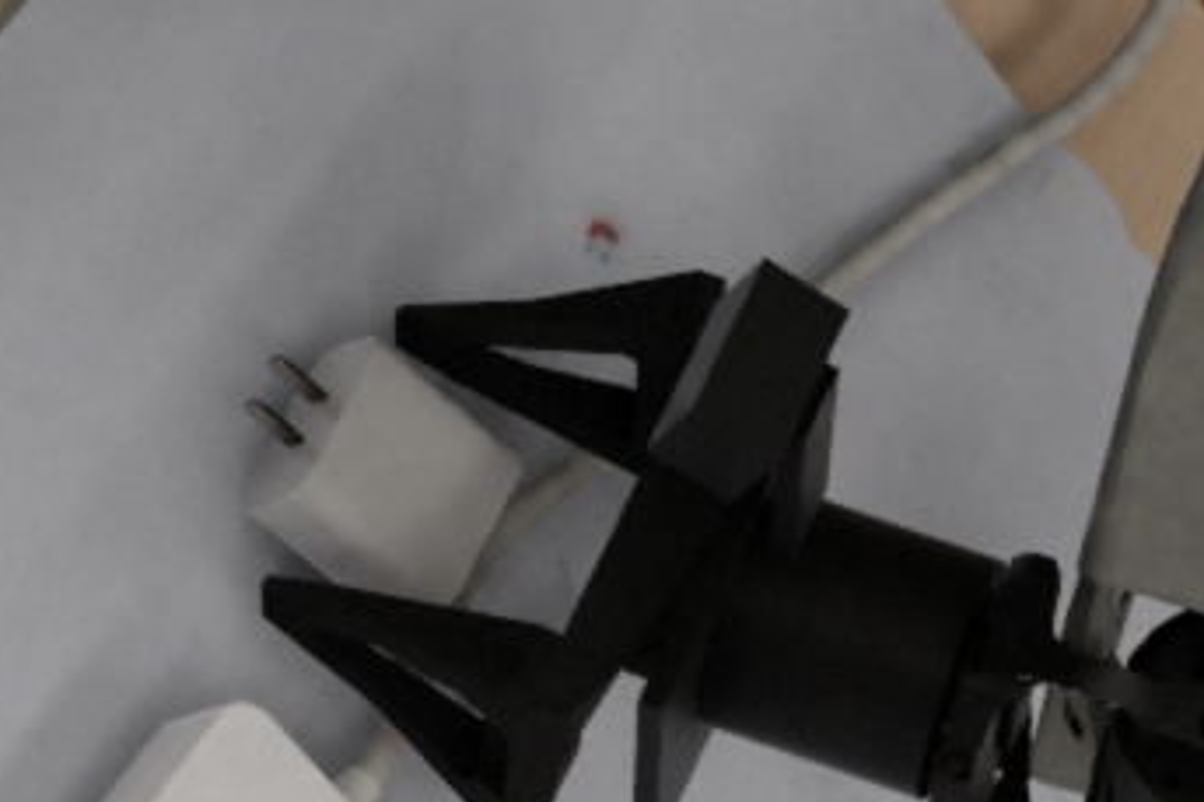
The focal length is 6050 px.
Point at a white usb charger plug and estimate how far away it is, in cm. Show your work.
Pixel: (355, 446)
Endpoints: (291, 407), (475, 558)
Span in the image = sqrt((475 - 291)^2 + (558 - 407)^2) = 238 px
True span: about 5.6 cm
Depth = focal length * true span / span in the image = 6050 * 5.6 / 238 = 142.4 cm
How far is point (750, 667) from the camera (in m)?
1.346
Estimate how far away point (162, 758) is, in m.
1.353
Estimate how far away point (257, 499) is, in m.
1.389
